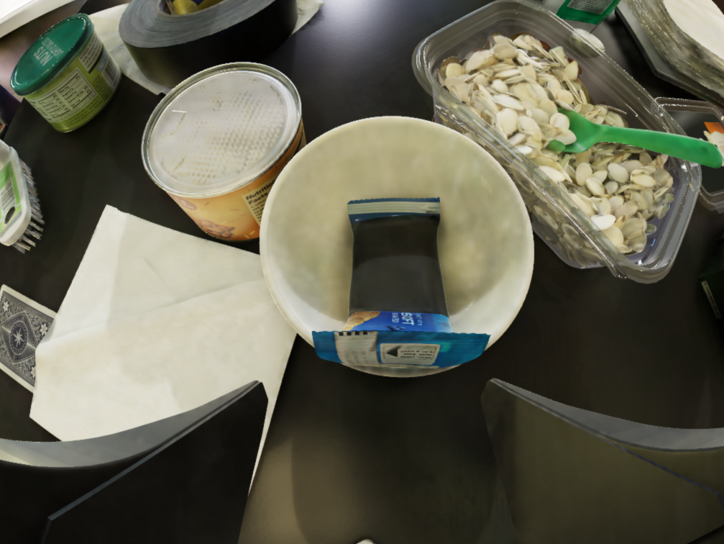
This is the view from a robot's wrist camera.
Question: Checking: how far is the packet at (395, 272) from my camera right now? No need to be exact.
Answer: 0.16 meters

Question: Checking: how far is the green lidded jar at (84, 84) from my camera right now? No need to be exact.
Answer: 0.20 meters

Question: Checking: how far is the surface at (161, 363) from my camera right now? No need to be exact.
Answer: 0.18 meters

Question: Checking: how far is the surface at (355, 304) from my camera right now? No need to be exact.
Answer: 0.15 meters

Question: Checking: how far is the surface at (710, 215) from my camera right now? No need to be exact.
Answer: 0.23 meters

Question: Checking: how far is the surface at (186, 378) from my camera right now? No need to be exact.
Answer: 0.18 meters

